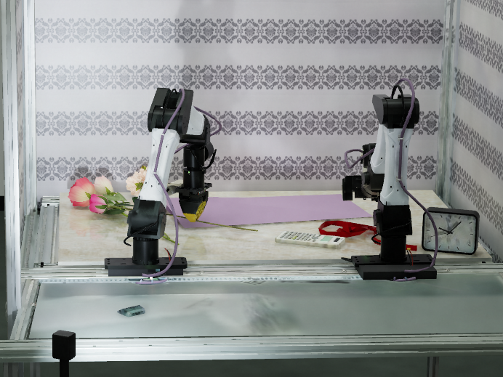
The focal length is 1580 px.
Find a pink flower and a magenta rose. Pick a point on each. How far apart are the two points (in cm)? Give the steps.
Pink flower: at (80, 192), depth ≈ 440.7 cm
Magenta rose: at (96, 203), depth ≈ 430.8 cm
Difference in the image plane ≈ 6.0 cm
Depth difference = 440.7 - 430.8 = 9.9 cm
Total distance = √(difference in the image plane² + depth difference²) = √(6.0² + 9.9²) = 11.6 cm
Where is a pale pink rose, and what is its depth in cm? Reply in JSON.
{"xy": [103, 182], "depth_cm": 446.0}
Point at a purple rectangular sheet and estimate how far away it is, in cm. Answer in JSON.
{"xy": [326, 203], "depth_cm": 451.5}
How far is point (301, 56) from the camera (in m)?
4.575
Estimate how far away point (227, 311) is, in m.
3.566
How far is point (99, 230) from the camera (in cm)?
421.2
